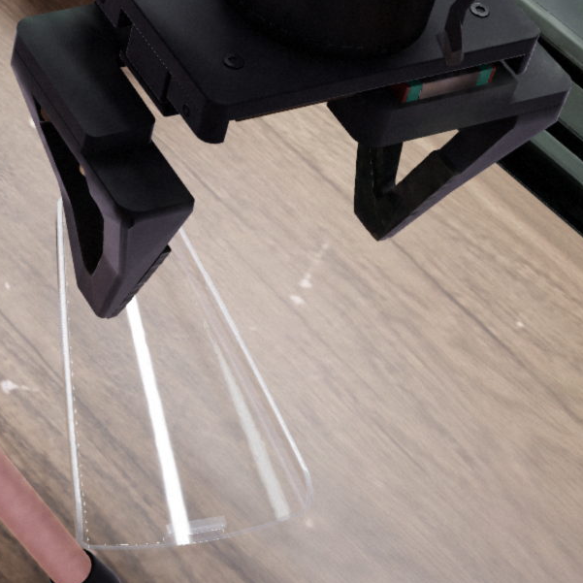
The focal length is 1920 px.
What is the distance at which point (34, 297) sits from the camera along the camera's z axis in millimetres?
667

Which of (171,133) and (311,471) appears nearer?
(311,471)

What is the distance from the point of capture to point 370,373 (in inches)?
26.38

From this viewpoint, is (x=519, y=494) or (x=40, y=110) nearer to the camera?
(x=40, y=110)

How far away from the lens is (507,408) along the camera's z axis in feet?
2.200

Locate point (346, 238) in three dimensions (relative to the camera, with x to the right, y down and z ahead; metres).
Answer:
(0.020, -0.020, 0.707)

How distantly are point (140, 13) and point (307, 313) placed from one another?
0.754 feet

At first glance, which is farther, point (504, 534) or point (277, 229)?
point (277, 229)

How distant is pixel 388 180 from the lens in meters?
0.577

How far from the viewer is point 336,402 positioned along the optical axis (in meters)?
0.660

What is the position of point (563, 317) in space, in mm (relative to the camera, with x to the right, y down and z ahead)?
(99, 10, 700)

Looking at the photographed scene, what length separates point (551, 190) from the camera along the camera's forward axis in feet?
2.515

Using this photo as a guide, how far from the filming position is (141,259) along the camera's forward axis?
1.615 ft

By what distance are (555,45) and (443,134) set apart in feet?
0.247

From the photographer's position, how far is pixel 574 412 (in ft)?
2.212

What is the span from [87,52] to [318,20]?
63 mm

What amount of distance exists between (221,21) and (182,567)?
0.208 meters
